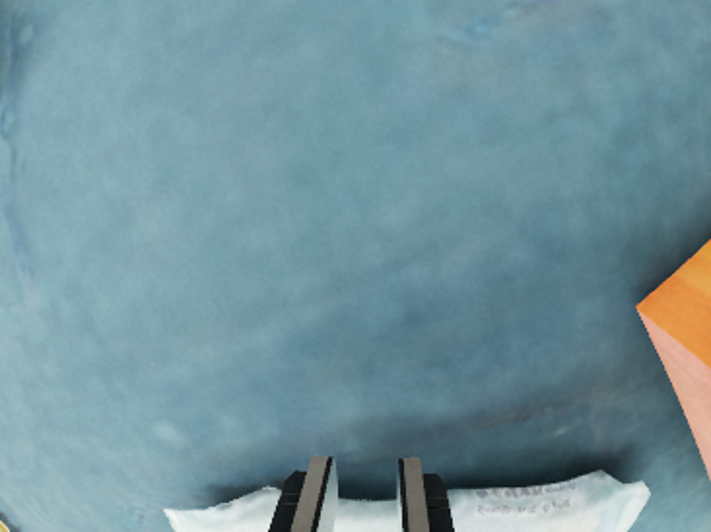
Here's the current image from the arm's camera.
Do you know how far the fingertips are from the spot at pixel 206,156?
Answer:
around 11.3 cm
To get my fingers lined up with the spot at pixel 152,195, which way and how far do I move sideways?
Answer:
left 6.8 cm
How deep is the spot at pixel 152,195 relative to the fingertips, in the gripper's pointing direction?
Answer:
around 2.4 cm
Required end-effector translation to the spot at pixel 636,360?
Answer:
right 9.9 cm; up 2.8 cm; forward 2.8 cm
Tell me whether the spot at pixel 152,195 is above or below the gripper axis in the wrist view, and how far.
Answer:
up 8.9 cm
